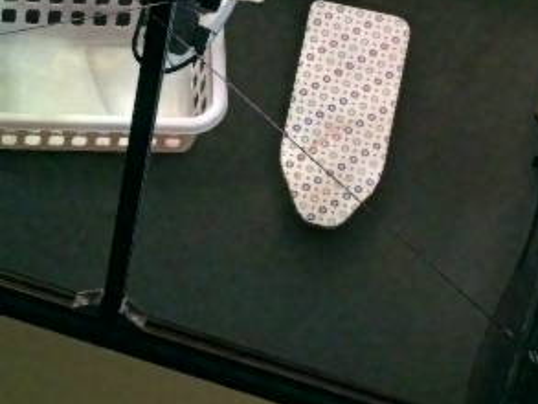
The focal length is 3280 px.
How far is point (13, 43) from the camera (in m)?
3.595
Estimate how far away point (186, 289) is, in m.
3.495
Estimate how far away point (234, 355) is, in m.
3.447
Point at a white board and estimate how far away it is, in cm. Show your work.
Pixel: (340, 118)
Opposite edges: (288, 107), (391, 129)
Apparent size = √((391 - 288)² + (129 - 107)²) = 105 px
Actual size ≈ 11.5 cm
Distance = focal length · actual size / apparent size = 3280 · 11.5 / 105 = 359.2 cm
